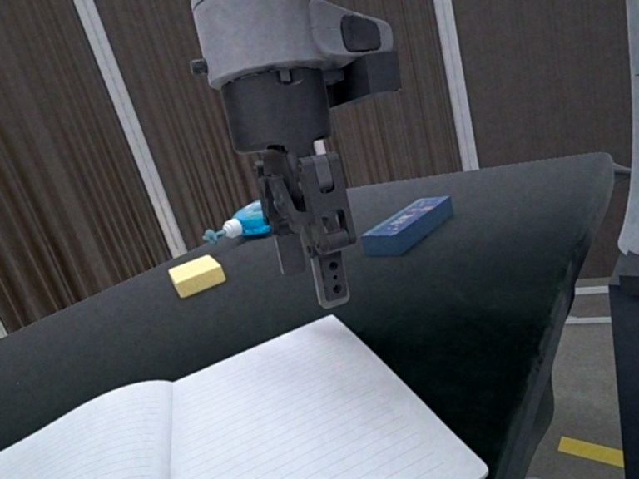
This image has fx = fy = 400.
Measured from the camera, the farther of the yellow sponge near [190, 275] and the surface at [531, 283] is the yellow sponge near [190, 275].
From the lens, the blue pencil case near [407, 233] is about 510 mm away.
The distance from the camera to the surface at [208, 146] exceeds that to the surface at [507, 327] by 941 mm.
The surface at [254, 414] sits 272 mm from the camera.
